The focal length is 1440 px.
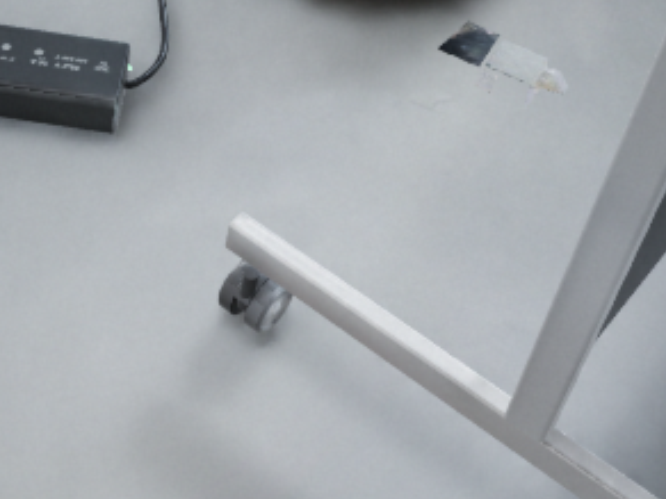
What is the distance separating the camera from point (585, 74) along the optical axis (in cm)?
151.0

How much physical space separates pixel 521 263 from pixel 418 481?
0.260 metres

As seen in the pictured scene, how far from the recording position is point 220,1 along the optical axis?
58.90 inches

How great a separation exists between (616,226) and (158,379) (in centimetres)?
43.0

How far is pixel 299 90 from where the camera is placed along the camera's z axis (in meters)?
1.427

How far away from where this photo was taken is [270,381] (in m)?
1.194

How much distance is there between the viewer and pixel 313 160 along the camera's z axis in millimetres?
1366

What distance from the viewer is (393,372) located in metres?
1.222

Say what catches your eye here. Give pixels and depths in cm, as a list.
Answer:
- charger (49, 85): 130.7 cm

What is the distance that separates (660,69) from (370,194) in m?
0.548

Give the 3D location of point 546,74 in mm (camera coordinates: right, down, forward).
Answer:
(218, -181, 1500)

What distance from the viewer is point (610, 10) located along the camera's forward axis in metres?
1.585

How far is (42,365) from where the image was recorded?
1166 mm

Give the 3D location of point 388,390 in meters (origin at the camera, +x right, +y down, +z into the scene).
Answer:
(0.045, 0.116, 1.209)
